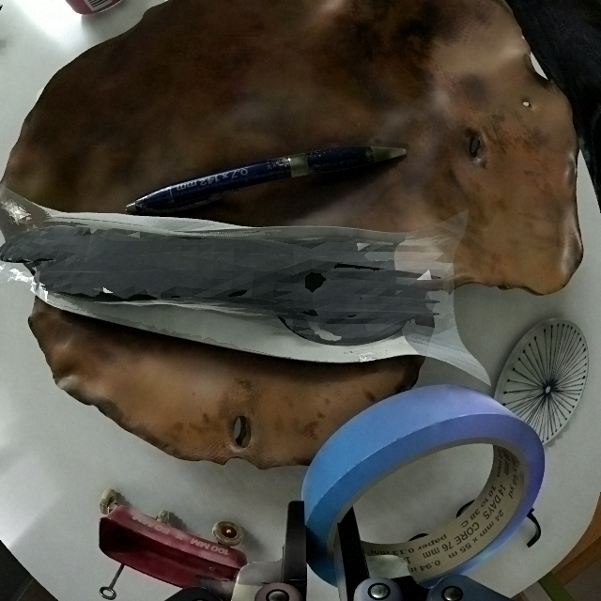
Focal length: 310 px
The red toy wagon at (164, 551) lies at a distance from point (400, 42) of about 0.35 meters.
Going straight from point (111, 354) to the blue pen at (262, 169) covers 0.11 meters.
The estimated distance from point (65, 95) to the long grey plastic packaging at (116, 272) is 0.11 meters.
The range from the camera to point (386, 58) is 0.12 meters.
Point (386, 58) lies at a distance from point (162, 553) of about 0.34 meters.
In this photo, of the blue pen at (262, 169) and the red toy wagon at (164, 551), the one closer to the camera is the blue pen.
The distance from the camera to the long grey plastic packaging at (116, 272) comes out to 0.10 meters.
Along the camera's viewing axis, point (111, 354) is 0.12 meters out.
